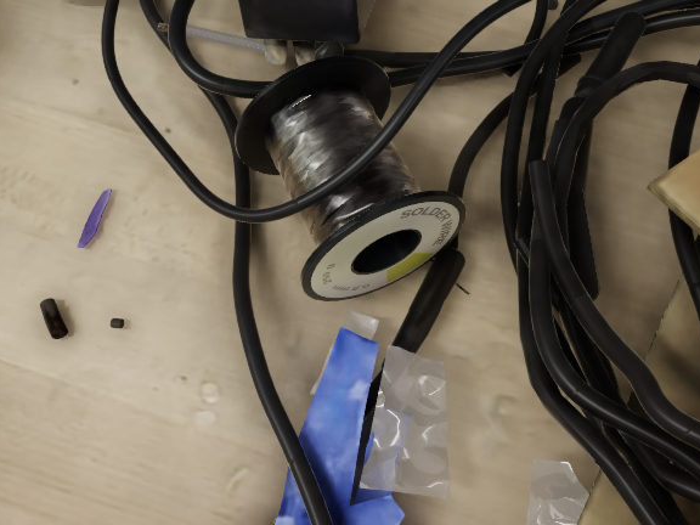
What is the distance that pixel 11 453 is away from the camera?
0.775ft

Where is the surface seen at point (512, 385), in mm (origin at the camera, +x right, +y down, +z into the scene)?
(52, 39, 240)

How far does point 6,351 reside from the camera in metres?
0.250

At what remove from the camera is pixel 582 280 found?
0.228 m

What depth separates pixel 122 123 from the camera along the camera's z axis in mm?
286

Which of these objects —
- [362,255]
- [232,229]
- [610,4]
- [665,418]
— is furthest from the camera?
[610,4]

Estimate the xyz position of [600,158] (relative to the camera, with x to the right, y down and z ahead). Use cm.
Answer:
(9.2, -3.8, 27.4)

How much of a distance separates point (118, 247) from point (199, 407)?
2.54 inches

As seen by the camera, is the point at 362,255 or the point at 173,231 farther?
the point at 173,231

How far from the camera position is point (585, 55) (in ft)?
0.965

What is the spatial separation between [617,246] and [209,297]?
14.0 cm

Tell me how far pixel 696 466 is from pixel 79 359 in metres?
0.184

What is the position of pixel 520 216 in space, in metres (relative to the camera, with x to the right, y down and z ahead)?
(0.055, -0.015, 0.241)

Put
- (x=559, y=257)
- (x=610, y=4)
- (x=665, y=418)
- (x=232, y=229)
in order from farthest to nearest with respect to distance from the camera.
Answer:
(x=610, y=4) → (x=232, y=229) → (x=559, y=257) → (x=665, y=418)

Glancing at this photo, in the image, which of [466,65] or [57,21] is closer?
[466,65]

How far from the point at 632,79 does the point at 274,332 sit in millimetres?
139

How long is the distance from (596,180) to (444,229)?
7.3cm

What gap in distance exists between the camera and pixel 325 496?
0.212 meters

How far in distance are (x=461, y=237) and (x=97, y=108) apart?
143 mm

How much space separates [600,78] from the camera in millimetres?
258

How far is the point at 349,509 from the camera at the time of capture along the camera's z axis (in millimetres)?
211

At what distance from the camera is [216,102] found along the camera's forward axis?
0.924 feet

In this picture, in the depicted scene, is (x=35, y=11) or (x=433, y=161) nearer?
(x=433, y=161)
